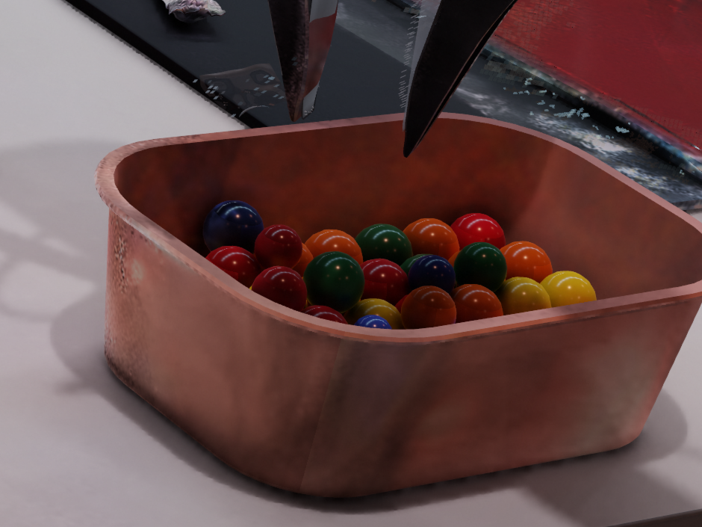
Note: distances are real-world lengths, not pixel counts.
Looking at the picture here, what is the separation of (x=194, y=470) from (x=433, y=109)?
4.33 inches

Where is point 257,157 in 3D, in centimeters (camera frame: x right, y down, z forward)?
(-2.6, -2.9, 101.8)

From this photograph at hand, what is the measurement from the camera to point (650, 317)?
982 millimetres

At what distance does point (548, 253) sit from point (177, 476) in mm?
173

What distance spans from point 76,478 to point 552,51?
391 millimetres

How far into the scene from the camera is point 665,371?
1006mm

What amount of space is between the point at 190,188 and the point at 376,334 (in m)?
0.111

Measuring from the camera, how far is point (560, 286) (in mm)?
1023

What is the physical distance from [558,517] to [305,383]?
0.284 feet

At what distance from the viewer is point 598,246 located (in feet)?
3.446

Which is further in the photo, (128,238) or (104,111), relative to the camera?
(104,111)

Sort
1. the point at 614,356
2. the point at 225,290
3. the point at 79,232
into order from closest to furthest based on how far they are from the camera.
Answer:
the point at 225,290, the point at 614,356, the point at 79,232

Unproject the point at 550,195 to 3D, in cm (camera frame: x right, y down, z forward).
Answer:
(5.7, -1.9, 106.3)

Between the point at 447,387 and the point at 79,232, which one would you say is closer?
the point at 447,387

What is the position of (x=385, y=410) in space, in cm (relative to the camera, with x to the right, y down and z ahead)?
(0.9, 3.7, 93.2)

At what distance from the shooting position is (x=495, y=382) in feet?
3.131

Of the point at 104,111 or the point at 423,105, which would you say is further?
the point at 104,111

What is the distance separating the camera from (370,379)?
0.923m

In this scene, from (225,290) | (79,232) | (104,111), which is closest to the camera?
(225,290)

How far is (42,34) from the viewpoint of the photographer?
118.9 centimetres

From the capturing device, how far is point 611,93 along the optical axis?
1237 millimetres

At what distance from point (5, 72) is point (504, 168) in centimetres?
17.6

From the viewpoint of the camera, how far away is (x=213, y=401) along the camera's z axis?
941 mm
